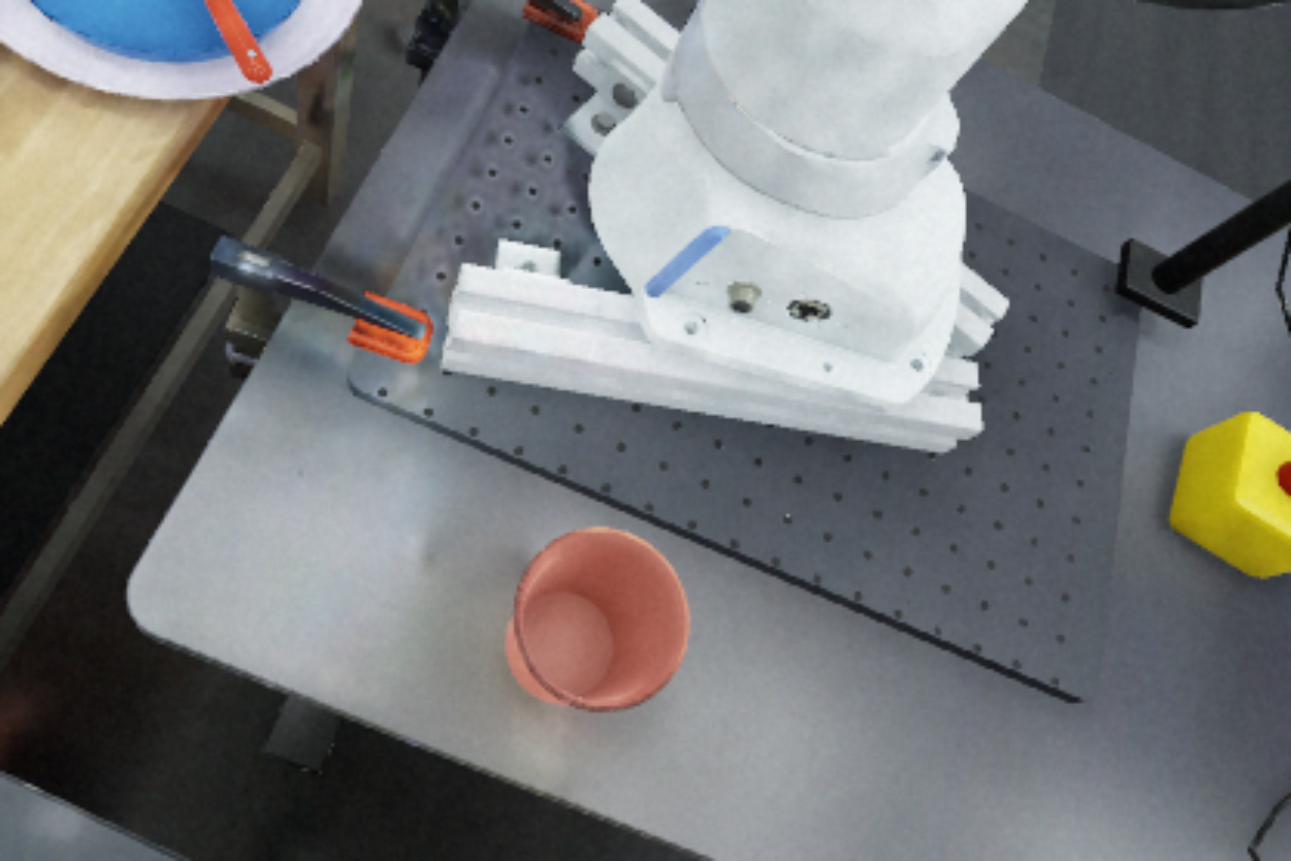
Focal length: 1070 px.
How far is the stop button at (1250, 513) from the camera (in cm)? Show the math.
True size ≈ 9.0 cm
Endpoints: (1227, 563), (1289, 434)
Apparent size = sqrt((1289 - 1227)^2 + (563 - 434)^2) = 143 px
Depth = focal length * true size / apparent size = 1070 * 9.0 / 143 = 67.3 cm
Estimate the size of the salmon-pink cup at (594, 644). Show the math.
True size ≈ 8.0 cm
Endpoints: (581, 709), (620, 529)
Apparent size = sqrt((620 - 581)^2 + (709 - 529)^2) = 184 px
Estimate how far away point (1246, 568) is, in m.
0.684
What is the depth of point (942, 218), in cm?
54.0
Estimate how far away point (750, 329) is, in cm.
56.7
